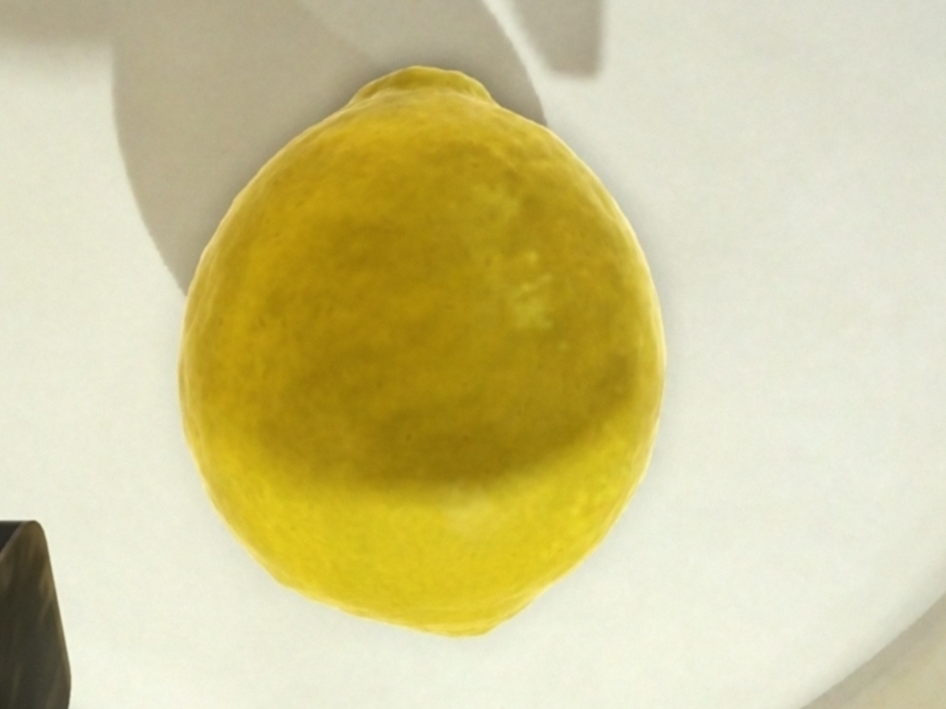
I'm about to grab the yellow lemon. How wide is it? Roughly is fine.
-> 6 centimeters.
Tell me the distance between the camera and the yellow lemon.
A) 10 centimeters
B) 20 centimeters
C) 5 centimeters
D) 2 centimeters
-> A) 10 centimeters
